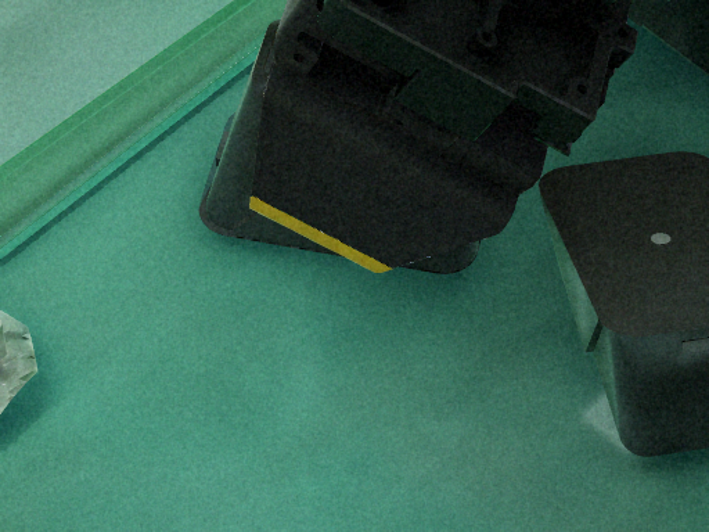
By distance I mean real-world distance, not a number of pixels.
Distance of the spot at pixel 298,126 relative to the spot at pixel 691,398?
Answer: roughly 10.6 cm
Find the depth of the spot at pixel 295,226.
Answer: roughly 55.7 cm
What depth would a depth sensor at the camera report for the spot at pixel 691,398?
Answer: roughly 55.4 cm
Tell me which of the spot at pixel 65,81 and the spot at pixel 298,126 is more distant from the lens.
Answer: the spot at pixel 65,81
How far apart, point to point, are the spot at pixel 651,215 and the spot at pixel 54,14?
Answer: roughly 18.5 cm
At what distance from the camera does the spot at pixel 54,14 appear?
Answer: roughly 67.0 cm
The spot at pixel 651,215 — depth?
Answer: roughly 56.9 cm
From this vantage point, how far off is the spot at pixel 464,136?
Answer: roughly 51.4 cm
